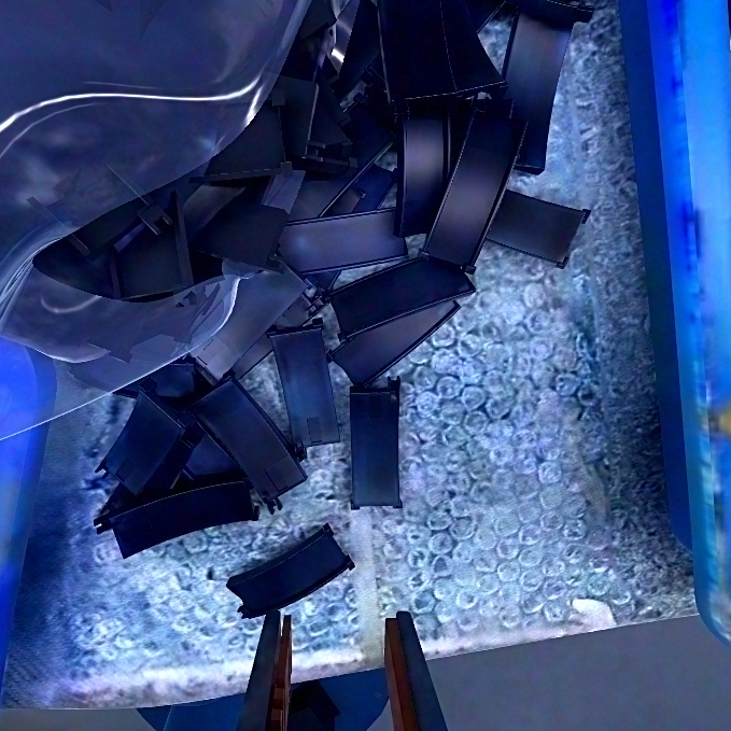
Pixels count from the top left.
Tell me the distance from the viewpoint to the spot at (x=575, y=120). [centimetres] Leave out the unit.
14.0
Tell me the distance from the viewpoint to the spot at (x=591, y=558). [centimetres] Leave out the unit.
19.0
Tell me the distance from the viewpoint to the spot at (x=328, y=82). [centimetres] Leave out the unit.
11.0
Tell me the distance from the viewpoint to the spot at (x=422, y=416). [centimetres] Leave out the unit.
16.5
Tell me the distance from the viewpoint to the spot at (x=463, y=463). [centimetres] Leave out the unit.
17.2
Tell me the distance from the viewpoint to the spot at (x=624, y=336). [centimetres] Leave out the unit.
16.4
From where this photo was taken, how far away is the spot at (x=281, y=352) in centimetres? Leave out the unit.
14.0
